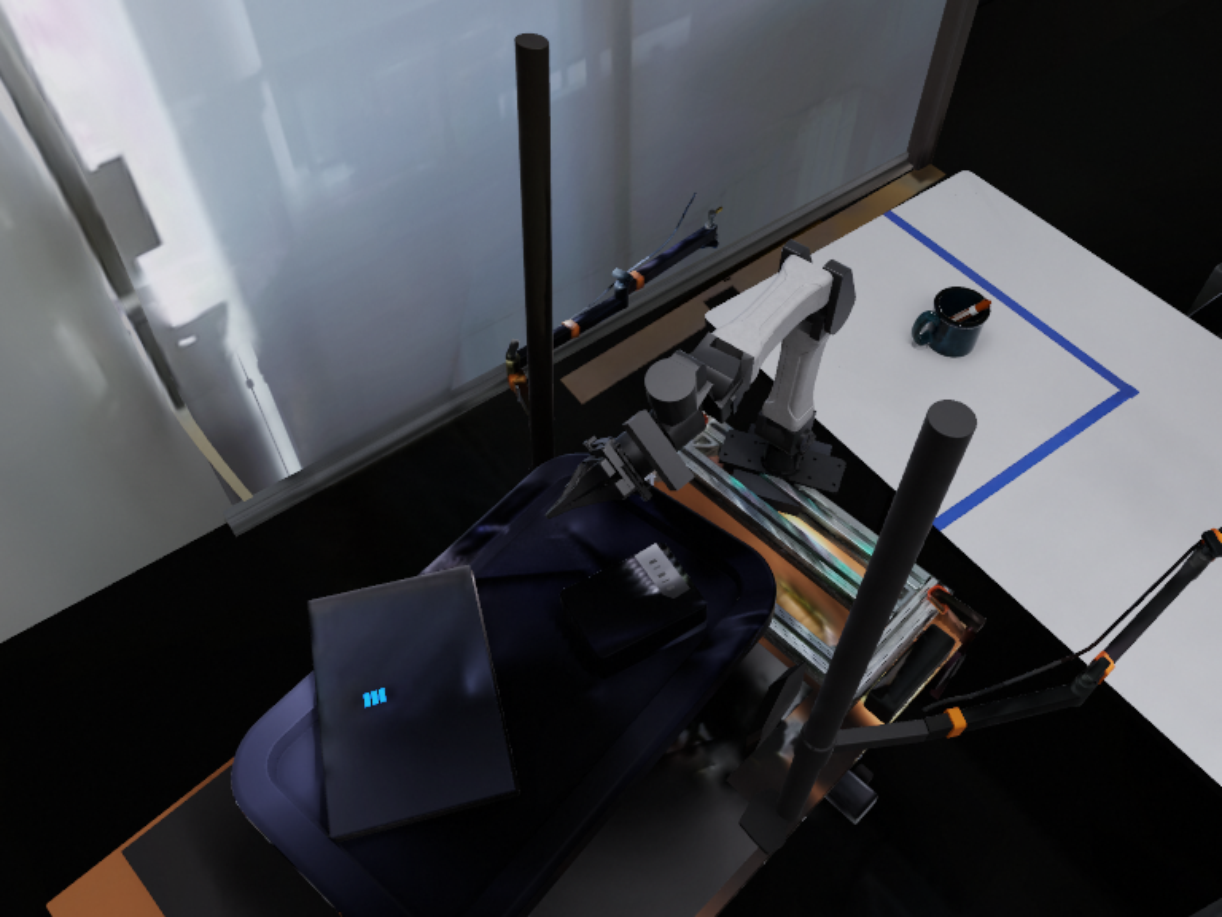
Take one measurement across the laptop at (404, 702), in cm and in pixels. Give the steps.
Actual size: about 21.3 cm
Opposite edges: (318, 721), (496, 683)
Apparent size = sqrt((496 - 318)^2 + (721 - 683)^2) = 182 px
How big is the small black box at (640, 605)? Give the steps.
Actual size: about 16.3 cm
Opposite edges: (576, 638), (692, 580)
Apparent size = sqrt((692 - 576)^2 + (638 - 580)^2) = 130 px
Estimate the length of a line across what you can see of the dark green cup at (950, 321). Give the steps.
Actual size: about 12.8 cm
Opposite edges: (936, 351), (966, 288)
Apparent size = sqrt((966 - 936)^2 + (351 - 288)^2) = 70 px
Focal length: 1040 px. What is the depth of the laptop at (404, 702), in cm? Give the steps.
Distance = focal length * actual size / apparent size = 1040 * 21.3 / 182 = 121.7 cm
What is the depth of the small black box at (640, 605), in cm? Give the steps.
Distance = focal length * actual size / apparent size = 1040 * 16.3 / 130 = 130.4 cm
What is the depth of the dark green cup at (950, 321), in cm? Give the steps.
Distance = focal length * actual size / apparent size = 1040 * 12.8 / 70 = 190.2 cm
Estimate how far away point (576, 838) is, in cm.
115.2
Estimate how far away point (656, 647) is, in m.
1.30
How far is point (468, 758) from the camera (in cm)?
120.8
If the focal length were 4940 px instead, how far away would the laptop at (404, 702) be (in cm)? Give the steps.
Distance = focal length * actual size / apparent size = 4940 * 21.3 / 182 = 578.1 cm
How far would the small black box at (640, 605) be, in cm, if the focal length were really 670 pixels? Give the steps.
Distance = focal length * actual size / apparent size = 670 * 16.3 / 130 = 84.0 cm
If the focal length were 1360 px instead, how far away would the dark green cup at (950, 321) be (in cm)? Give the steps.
Distance = focal length * actual size / apparent size = 1360 * 12.8 / 70 = 248.7 cm
